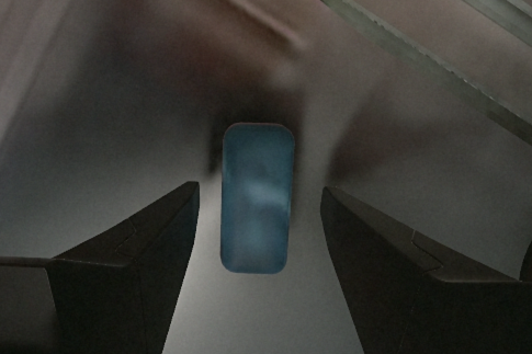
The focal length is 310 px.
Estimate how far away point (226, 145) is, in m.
0.101
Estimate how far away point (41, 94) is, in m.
0.116
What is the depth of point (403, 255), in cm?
6.2
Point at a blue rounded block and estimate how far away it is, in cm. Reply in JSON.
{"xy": [260, 215], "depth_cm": 10.2}
